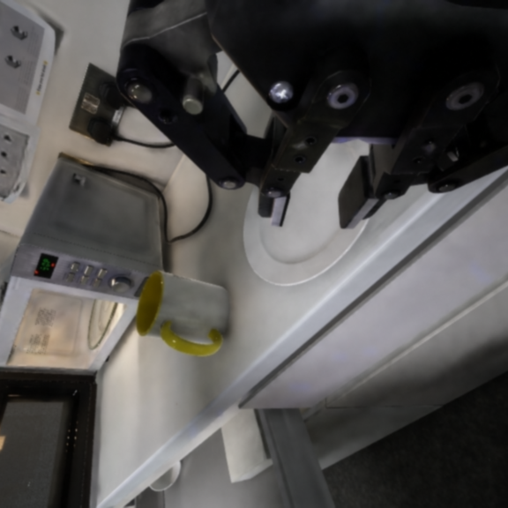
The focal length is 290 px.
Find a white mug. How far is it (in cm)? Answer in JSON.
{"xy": [177, 298], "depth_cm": 34.4}
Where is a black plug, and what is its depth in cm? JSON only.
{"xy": [98, 124], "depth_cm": 62.3}
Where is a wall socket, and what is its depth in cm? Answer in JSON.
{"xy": [94, 83], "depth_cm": 59.2}
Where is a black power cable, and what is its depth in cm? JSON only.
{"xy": [149, 183], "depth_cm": 72.9}
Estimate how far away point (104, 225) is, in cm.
57.1
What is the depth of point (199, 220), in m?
0.55
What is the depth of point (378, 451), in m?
1.02
